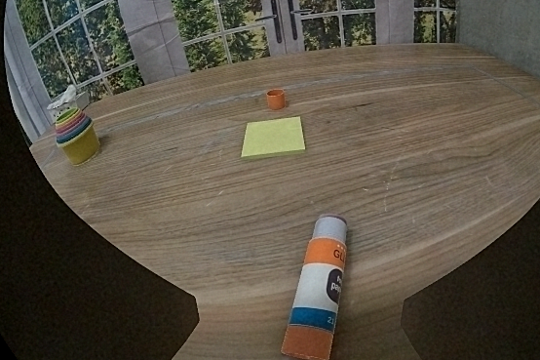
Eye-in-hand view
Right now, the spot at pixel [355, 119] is 29.4 cm from the gripper tips.
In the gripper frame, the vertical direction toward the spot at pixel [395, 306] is down.
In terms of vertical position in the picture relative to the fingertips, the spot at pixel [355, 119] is further up.
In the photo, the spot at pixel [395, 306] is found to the right of the gripper.
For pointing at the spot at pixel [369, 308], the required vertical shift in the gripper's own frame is down.
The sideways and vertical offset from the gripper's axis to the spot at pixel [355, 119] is 6.9 cm to the right and 10.9 cm up.
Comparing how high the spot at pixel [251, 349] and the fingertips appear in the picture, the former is lower.
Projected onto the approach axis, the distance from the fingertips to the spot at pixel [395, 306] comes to 6.7 cm.
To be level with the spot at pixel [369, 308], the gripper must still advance 6.9 cm.
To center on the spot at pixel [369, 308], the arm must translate right.
